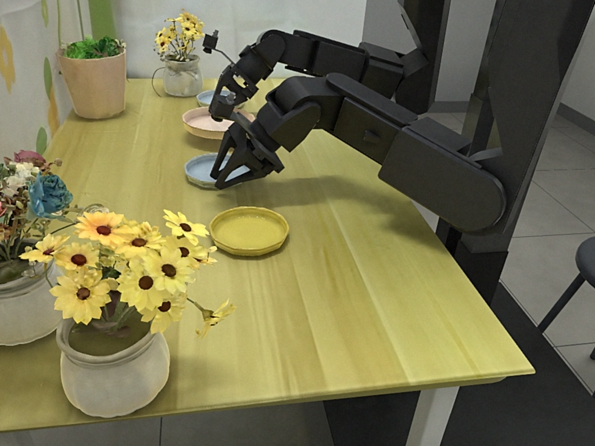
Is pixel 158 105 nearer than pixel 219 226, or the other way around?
pixel 219 226

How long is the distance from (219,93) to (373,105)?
0.394 meters

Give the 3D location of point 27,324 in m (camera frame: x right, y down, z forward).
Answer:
(-0.261, 0.098, 0.485)

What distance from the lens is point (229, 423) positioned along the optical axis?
4.209ft

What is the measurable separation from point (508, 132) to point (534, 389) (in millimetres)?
767

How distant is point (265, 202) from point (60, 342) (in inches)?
16.07

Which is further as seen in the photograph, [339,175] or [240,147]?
[339,175]

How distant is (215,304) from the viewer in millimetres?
570

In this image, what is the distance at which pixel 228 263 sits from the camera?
2.087 feet

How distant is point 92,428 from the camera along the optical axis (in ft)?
4.103

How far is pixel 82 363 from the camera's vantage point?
16.07 inches

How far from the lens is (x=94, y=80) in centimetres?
96.4

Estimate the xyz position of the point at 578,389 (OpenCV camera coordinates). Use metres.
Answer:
(0.637, 0.377, 1.135)

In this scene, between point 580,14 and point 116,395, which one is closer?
point 116,395

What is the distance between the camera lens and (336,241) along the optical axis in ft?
2.270

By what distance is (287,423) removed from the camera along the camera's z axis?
4.244ft

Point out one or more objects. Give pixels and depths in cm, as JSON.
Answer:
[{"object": "pink pot", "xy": [99, 87], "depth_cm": 97.6}, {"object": "yellow saucer", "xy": [229, 235], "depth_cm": 68.5}, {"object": "dark grey disc", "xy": [584, 251], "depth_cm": 121.3}, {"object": "potted yellow flowers", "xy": [97, 346], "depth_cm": 41.7}]

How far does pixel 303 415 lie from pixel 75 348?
1.004 metres
